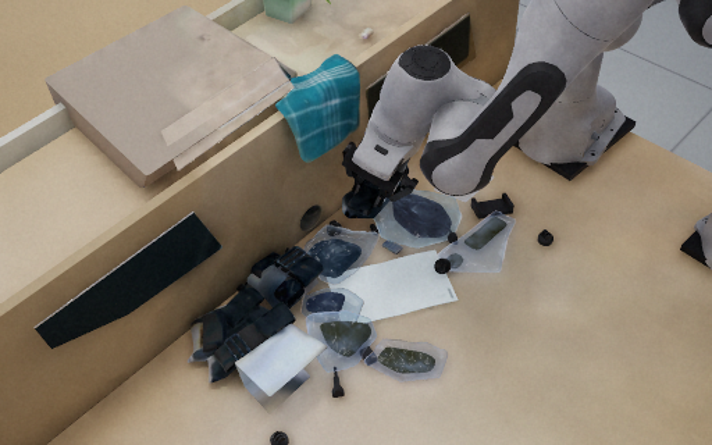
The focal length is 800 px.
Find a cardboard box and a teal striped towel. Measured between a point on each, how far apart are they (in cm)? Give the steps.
Cardboard box: at (124, 84), depth ≈ 124.4 cm
Teal striped towel: at (320, 102), depth ≈ 123.3 cm
Offset across the image ≈ 30.7 cm
Depth offset = 124.4 − 123.3 = 1.1 cm
Distance = √(offset across the image² + depth offset²) = √(30.7² + 1.1²) = 30.7 cm
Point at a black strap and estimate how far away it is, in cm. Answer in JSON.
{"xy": [289, 281], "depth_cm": 131.0}
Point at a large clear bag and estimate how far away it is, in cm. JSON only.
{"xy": [348, 251], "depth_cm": 136.6}
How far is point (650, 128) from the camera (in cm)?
265.0
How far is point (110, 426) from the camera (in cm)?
121.0
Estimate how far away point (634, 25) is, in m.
1.208
